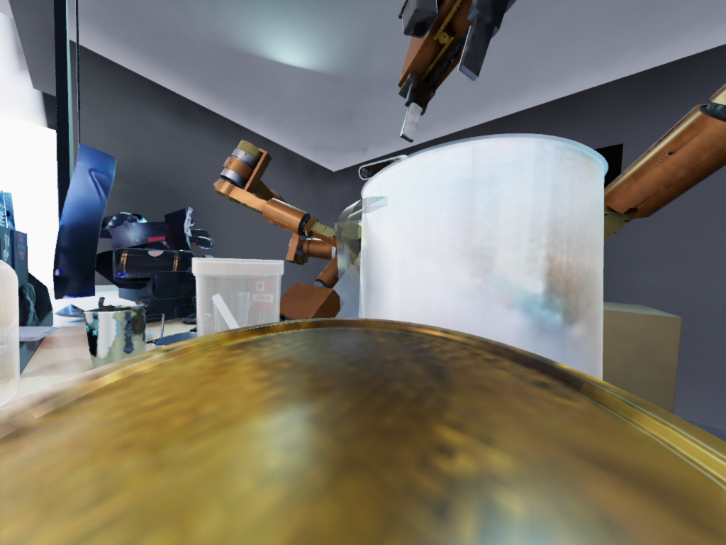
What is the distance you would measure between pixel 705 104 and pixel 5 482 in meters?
0.526

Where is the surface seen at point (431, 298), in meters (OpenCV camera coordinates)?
(0.034, 0.013, 0.106)

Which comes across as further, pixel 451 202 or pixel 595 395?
pixel 451 202

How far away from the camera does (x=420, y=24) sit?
0.197m

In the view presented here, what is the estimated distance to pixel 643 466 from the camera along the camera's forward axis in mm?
24

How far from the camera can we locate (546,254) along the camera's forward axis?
9.4 cm

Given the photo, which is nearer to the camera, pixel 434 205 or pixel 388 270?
pixel 434 205

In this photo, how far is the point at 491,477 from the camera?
22mm

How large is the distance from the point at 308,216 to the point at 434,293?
48.7cm

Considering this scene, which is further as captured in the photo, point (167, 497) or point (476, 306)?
point (476, 306)

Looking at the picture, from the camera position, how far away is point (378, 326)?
0.237 feet

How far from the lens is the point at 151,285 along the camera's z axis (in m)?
0.667

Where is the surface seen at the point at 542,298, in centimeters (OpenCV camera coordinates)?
(7.8, 1.1, 9.3)

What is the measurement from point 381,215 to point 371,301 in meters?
0.057

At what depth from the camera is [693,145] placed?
240mm

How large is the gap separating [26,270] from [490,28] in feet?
3.391

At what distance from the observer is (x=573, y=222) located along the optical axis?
0.319ft
